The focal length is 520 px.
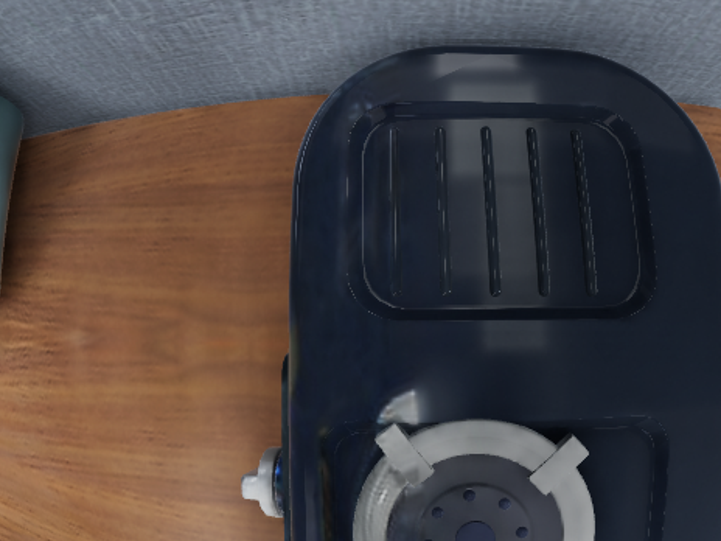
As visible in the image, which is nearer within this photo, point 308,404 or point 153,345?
point 308,404

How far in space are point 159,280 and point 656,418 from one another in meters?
0.21

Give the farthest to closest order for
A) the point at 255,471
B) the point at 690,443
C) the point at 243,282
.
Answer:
1. the point at 243,282
2. the point at 255,471
3. the point at 690,443

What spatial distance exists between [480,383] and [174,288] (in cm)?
14.5

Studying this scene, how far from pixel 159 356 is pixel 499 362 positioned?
0.500ft

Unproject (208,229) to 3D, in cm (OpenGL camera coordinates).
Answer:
(-6.9, 1.9, -22.8)

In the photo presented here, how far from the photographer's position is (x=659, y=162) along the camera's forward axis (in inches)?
6.10

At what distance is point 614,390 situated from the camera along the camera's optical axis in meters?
0.15

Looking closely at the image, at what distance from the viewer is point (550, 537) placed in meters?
0.14

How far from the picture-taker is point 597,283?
156 millimetres

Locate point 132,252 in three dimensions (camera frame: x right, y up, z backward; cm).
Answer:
(-11.0, 0.9, -23.3)

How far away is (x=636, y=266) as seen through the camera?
155 mm

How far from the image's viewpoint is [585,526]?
138 mm

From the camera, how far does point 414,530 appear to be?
14.9cm

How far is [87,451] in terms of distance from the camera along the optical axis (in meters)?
0.22

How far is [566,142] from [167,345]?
186 mm

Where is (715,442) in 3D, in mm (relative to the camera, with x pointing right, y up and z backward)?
(117, -58, -136)

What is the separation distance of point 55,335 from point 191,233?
0.311 feet

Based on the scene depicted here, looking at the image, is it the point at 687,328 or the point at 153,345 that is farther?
the point at 153,345

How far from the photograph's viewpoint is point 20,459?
9.03 inches

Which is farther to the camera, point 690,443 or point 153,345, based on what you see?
point 153,345

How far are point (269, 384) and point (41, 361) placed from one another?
0.437 ft

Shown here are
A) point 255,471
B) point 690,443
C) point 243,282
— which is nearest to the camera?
point 690,443
